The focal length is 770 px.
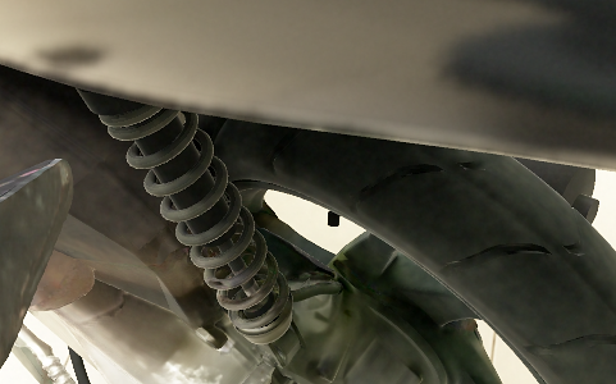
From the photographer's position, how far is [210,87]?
288 mm

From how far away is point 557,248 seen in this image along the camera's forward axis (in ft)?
1.447

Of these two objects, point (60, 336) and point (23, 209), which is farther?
point (60, 336)

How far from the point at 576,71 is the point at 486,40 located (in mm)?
25

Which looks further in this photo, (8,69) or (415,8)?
(8,69)

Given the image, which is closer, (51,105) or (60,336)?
(51,105)

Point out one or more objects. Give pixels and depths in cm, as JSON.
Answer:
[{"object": "metal lever", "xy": [28, 344], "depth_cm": 62.8}]

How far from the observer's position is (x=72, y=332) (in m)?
0.614

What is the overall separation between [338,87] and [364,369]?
388 millimetres

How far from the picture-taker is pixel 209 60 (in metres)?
0.274

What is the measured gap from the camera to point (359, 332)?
597mm

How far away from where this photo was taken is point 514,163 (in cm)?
47.2

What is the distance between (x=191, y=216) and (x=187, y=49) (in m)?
0.186

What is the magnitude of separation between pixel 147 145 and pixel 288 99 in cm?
17.5

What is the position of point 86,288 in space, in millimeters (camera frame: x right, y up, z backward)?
(-160, -70, -568)

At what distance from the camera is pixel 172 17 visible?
26.5 centimetres

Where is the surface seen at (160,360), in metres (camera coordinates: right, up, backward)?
(-0.106, -0.122, -0.567)

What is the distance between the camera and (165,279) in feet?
1.735
